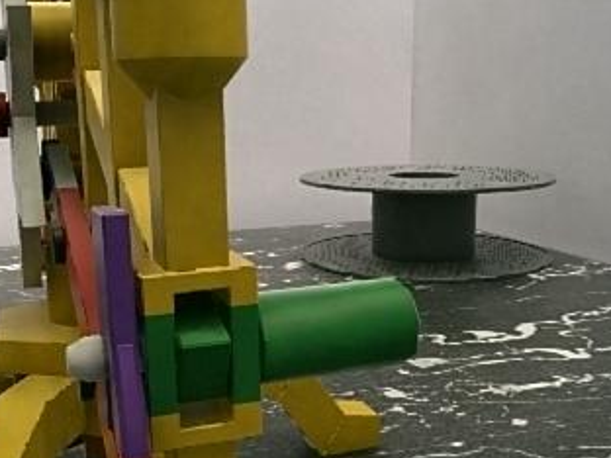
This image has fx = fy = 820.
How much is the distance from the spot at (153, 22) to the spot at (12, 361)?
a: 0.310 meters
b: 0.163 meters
b
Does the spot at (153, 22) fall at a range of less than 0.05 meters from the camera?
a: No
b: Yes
a
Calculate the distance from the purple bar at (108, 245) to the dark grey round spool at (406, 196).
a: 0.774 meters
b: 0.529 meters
b
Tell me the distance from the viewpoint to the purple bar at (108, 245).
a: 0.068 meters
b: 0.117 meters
b
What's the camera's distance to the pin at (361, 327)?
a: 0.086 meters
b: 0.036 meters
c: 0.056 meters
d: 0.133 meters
d
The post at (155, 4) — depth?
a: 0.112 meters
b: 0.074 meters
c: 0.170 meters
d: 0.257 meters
a
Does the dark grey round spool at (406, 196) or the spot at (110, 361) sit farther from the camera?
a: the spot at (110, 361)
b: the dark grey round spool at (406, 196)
b
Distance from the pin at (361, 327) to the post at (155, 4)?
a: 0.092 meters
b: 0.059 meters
b
